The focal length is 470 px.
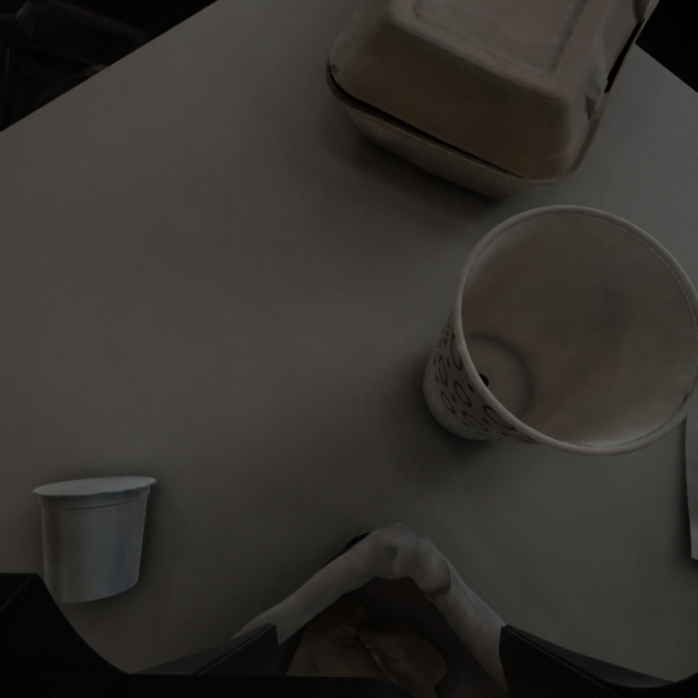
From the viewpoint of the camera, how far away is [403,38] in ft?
0.775

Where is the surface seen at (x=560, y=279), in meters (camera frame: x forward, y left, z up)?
(0.206, -0.093, 0.031)

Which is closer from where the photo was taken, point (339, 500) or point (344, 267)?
point (339, 500)

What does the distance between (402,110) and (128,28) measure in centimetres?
136.9

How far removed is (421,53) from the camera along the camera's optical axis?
23.7cm

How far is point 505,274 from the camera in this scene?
0.683 ft

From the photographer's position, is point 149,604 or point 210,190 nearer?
point 149,604

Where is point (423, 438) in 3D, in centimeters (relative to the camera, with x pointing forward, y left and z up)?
(25.9, -4.1, -4.9)

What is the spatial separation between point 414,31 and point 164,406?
23.2 cm

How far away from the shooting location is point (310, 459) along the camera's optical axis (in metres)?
0.252

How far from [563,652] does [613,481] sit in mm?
184

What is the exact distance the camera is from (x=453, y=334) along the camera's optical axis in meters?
0.171

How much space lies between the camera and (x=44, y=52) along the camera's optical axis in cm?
108.6

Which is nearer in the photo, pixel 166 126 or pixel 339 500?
pixel 339 500

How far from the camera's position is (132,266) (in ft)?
0.901

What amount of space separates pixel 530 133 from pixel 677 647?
272mm

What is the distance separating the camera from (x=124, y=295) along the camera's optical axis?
270 millimetres
